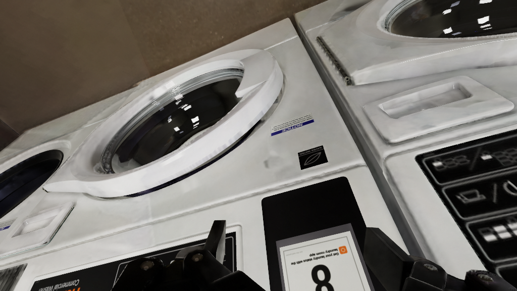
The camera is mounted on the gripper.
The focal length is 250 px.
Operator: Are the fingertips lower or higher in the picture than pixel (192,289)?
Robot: higher
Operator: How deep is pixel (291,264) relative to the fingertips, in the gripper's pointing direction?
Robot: roughly 8.1 cm
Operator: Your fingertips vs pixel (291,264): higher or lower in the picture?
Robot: higher
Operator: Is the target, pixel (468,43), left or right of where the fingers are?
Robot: right
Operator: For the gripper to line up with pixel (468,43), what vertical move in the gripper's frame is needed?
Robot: 16.9 cm up
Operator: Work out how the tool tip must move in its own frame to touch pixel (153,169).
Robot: 18.7 cm to the left, 1.7 cm down, 24.8 cm forward
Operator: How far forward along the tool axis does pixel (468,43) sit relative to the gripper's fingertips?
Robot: roughly 19.7 cm
